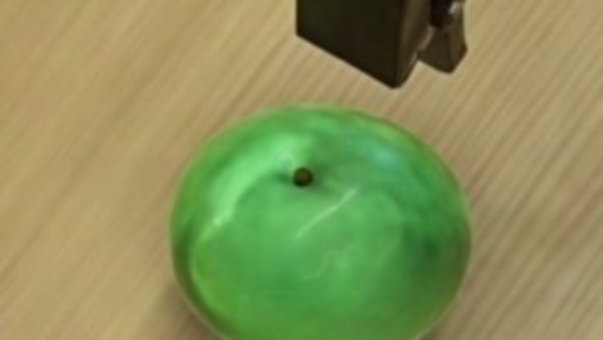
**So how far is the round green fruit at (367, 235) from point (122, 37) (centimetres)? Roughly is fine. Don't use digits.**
fourteen centimetres

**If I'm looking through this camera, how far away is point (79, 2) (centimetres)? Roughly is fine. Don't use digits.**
one hundred six centimetres

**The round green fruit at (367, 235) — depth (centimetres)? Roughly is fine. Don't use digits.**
ninety-five centimetres

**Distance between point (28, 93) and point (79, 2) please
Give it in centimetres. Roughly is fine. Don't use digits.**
three centimetres

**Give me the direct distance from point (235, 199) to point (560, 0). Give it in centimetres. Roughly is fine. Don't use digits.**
fifteen centimetres

